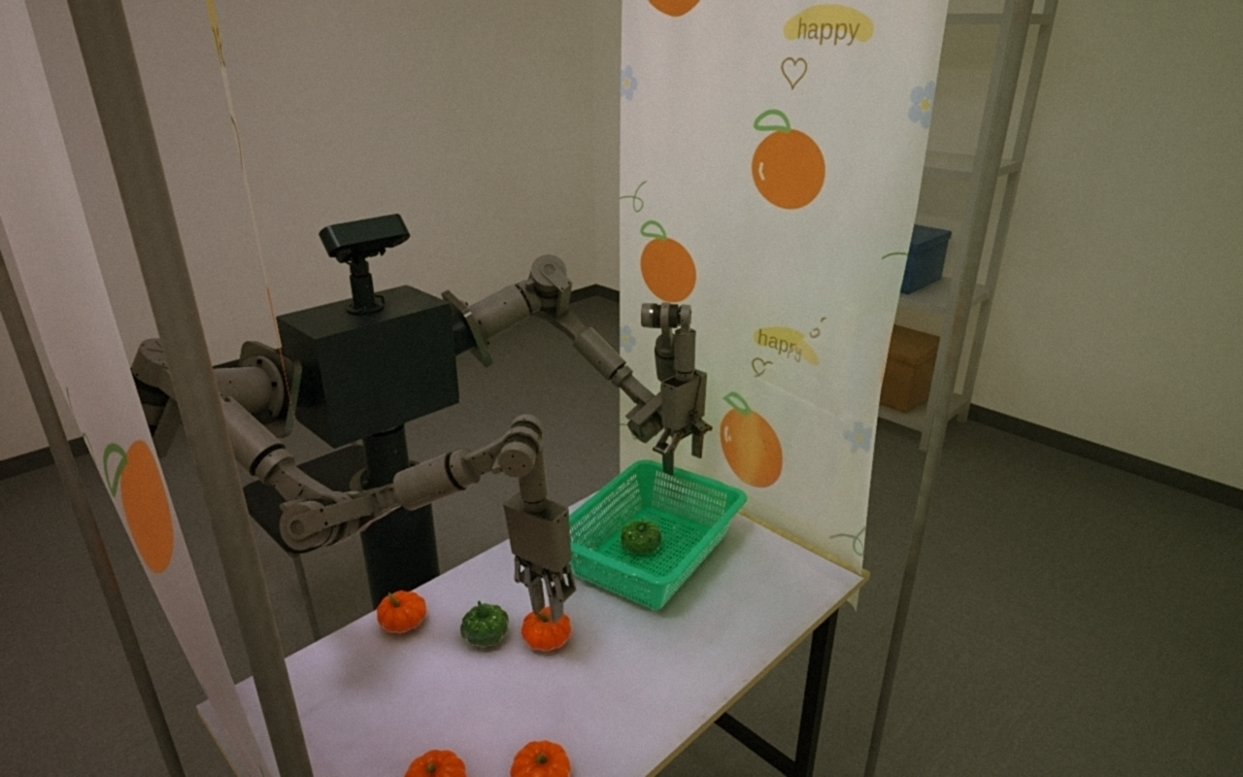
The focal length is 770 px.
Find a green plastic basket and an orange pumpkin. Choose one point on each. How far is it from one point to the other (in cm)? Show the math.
Green plastic basket: at (646, 471), depth ≈ 168.7 cm
Orange pumpkin: at (410, 609), depth ≈ 135.0 cm
Offset across the image ≈ 47.0 cm
Depth offset = 168.7 - 135.0 = 33.7 cm
Straight-line distance = √(offset across the image² + depth offset²) = √(47.0² + 33.7²) = 57.8 cm
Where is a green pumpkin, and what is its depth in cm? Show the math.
Location: (486, 626)
Opposite edges: (462, 619), (507, 630)
Size in the image = √((507 - 462)² + (630 - 619)²) = 46 px
Real size ≈ 8.1 cm
Distance = focal length · real size / size in the image = 770 · 8.1 / 46 = 135.6 cm
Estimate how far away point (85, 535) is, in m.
1.148
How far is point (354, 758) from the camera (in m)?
1.131
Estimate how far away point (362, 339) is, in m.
1.380
